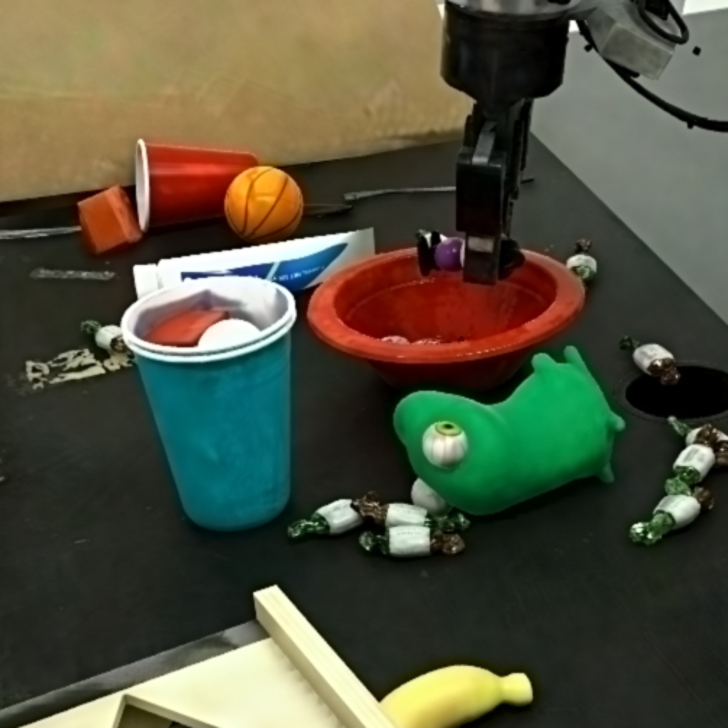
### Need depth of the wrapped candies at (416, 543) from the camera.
Roughly 964 millimetres

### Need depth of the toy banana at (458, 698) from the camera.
Roughly 823 millimetres

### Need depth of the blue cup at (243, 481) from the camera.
Roughly 994 millimetres

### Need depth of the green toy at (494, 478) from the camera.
Roughly 973 millimetres

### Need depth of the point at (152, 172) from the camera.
Roughly 1410 millimetres

